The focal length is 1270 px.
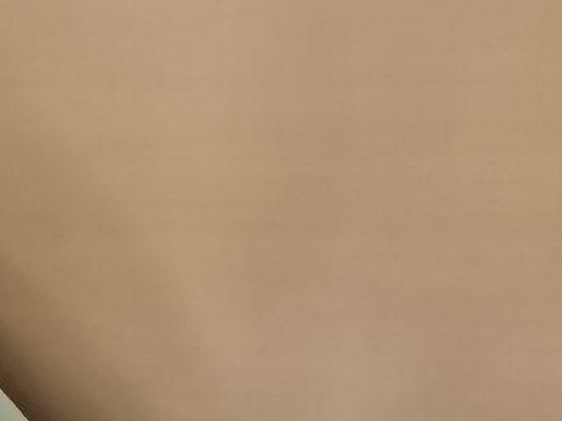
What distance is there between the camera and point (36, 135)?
0.411 feet

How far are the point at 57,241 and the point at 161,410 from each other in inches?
0.81

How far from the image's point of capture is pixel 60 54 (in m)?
0.12

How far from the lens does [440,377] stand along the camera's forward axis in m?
0.12

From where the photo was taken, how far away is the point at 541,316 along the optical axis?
11.4 cm

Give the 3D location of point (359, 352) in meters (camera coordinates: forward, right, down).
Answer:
(0.121, 0.007, 0.013)

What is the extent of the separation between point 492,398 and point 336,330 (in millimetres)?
16

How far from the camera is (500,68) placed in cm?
10.8

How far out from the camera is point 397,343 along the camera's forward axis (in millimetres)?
119

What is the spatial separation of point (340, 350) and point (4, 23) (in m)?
0.04

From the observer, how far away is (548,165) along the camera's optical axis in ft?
0.36

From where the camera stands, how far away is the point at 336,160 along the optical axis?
11.5cm

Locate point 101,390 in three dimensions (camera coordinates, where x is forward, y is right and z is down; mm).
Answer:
(133, -19, 19)

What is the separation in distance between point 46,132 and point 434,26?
40mm

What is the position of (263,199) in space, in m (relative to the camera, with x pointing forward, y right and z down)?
(0.119, -0.002, -0.001)

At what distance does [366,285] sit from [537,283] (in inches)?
0.61

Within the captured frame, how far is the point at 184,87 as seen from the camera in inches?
4.65
